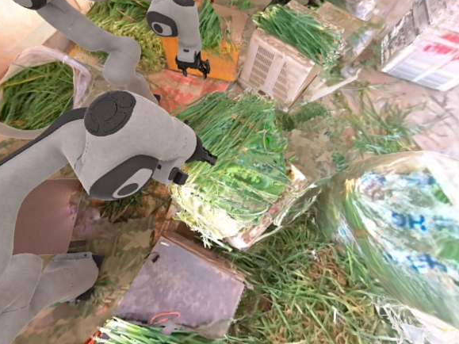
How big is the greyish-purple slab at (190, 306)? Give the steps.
Actual size ≈ 36.2 cm
Opposite edges: (137, 275), (228, 329)
Apparent size = √((228 − 137)² + (329 − 275)²) = 106 px
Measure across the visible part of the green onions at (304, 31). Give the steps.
Actual size ≈ 49.0 cm
Opposite edges: (267, 6), (339, 55)
Apparent size = √((339 − 267)² + (55 − 6)²) = 87 px
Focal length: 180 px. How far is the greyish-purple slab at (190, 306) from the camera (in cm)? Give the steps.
Depth = focal length × actual size ÷ apparent size = 180 × 36.2 ÷ 106 = 61.5 cm
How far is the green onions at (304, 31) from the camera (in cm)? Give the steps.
Depth = focal length × actual size ÷ apparent size = 180 × 49.0 ÷ 87 = 101.4 cm
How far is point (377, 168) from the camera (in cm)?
71.9
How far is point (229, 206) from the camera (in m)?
0.585
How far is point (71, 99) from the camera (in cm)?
81.3
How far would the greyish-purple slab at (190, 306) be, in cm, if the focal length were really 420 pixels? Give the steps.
Depth = focal length × actual size ÷ apparent size = 420 × 36.2 ÷ 106 = 143.4 cm
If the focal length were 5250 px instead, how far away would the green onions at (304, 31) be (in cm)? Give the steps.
Depth = focal length × actual size ÷ apparent size = 5250 × 49.0 ÷ 87 = 2956.9 cm
